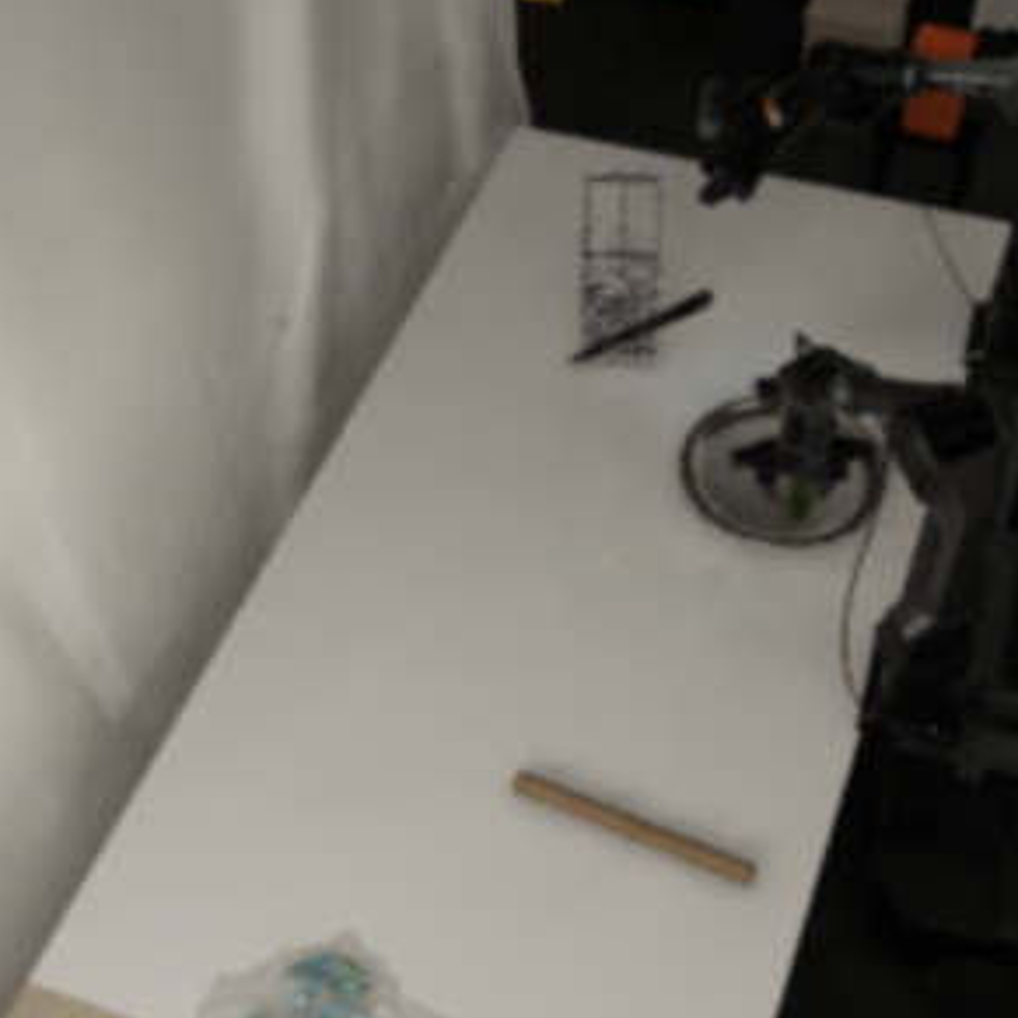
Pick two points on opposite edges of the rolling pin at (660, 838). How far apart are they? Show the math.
Actual size ≈ 27.8 cm
Edges: (514, 780), (751, 875)
Size in pixels = √((751 − 514)² + (875 − 780)²) = 255 px
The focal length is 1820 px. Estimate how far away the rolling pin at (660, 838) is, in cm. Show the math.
Distance from the camera = focal length × actual size / size in pixels = 1820 × 27.8 / 255 = 198.4 cm
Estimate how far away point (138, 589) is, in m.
2.198
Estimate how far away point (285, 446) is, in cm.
247.7
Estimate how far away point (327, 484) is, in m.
2.355
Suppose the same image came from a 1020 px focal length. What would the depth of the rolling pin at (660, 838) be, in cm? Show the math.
Distance from the camera = focal length × actual size / size in pixels = 1020 × 27.8 / 255 = 111.2 cm
